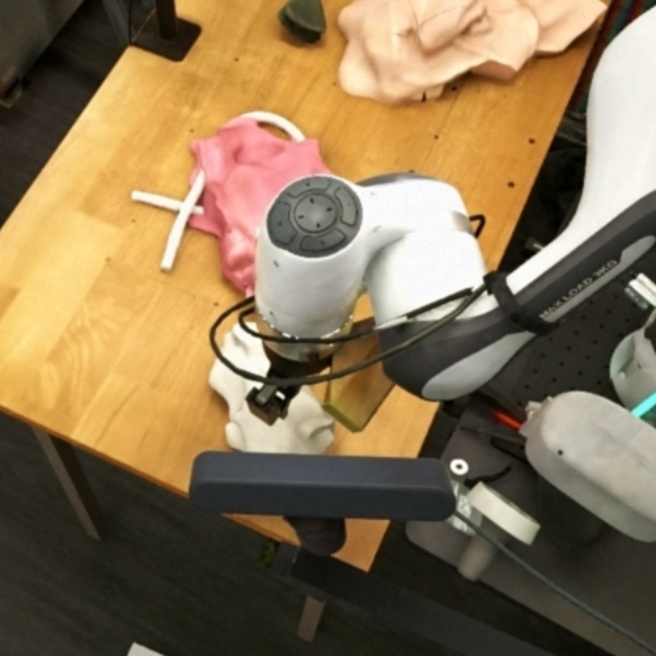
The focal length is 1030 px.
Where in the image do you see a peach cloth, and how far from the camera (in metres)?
(479, 22), 1.388 metres

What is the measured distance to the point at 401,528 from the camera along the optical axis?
2.053 meters

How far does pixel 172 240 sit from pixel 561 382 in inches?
20.63

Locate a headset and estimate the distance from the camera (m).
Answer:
(646, 500), 1.045 m

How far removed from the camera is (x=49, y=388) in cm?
119.6

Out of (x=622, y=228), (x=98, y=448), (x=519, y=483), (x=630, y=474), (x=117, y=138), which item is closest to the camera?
(x=622, y=228)

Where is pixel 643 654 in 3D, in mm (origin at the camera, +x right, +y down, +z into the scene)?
(359, 371, 1192)

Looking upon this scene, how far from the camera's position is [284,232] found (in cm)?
75.2

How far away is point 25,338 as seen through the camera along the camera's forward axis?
4.013ft

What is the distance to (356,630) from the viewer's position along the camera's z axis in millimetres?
1959

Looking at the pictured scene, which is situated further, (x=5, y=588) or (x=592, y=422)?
(x=5, y=588)

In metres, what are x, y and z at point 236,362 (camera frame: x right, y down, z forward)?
(-0.103, 0.038, 1.150)

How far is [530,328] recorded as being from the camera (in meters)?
0.744

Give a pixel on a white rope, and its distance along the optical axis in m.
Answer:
(197, 193), 1.299 m

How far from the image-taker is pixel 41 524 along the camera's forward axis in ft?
6.606

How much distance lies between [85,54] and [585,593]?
190.3 cm

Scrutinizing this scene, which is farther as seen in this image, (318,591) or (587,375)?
(587,375)

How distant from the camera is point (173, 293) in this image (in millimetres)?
1262

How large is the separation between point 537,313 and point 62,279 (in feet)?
2.340

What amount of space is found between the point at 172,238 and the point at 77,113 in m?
1.331
